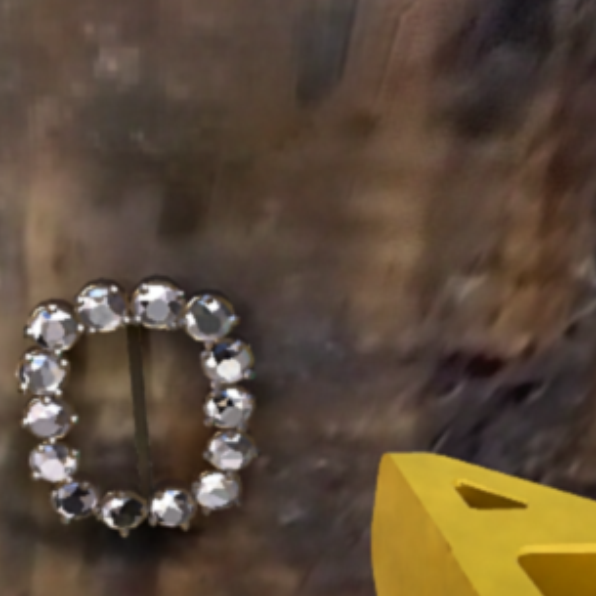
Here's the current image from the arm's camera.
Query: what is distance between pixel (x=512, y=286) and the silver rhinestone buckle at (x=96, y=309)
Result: Approx. 44 millimeters
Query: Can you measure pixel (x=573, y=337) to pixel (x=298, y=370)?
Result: Approx. 30 millimeters
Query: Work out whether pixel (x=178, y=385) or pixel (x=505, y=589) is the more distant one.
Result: Pixel (x=178, y=385)
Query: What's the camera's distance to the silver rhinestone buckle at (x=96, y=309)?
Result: Approx. 94 millimeters
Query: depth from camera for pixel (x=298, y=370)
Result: Approx. 105 millimeters
